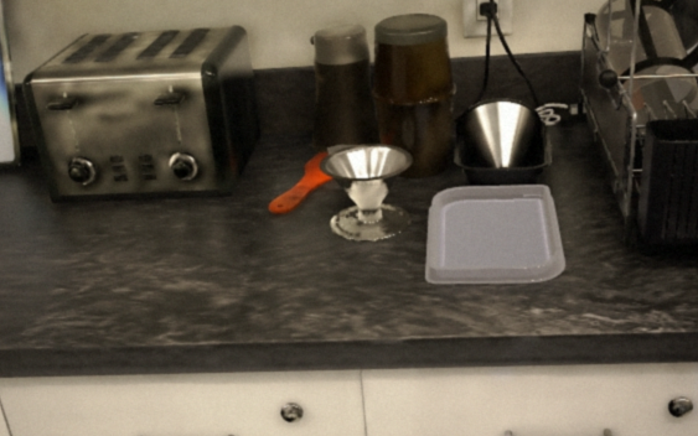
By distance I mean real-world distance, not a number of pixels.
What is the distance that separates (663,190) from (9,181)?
3.098 feet

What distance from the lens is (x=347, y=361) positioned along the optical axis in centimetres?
87.2

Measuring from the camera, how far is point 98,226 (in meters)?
1.145

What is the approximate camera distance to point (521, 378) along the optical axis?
877 millimetres

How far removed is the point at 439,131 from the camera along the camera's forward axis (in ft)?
3.847

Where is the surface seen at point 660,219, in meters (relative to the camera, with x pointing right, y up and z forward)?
(0.319, -0.002, 0.884)

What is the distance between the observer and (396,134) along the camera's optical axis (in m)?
1.173

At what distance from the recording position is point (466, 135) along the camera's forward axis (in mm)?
1195

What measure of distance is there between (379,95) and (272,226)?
0.762ft

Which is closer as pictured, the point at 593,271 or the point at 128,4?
the point at 593,271

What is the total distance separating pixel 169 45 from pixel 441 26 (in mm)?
388

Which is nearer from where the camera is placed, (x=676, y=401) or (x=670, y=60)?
(x=676, y=401)

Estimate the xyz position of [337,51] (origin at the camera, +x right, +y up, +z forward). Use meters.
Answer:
(-0.016, 0.239, 1.237)

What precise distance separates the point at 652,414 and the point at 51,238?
759mm

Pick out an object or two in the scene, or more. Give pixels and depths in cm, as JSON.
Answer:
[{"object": "translucent plastic tray lid", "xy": [465, 245], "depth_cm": 101.3}, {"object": "black dish rack", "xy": [622, 152], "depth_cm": 95.6}, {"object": "brown canister", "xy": [418, 69], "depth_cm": 112.4}, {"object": "silver metal funnel", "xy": [502, 143], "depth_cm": 115.4}, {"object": "toaster", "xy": [117, 107], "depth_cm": 114.4}]

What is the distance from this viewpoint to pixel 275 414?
92.2 centimetres

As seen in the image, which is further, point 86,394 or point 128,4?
point 128,4

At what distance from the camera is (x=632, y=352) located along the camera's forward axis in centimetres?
84.3
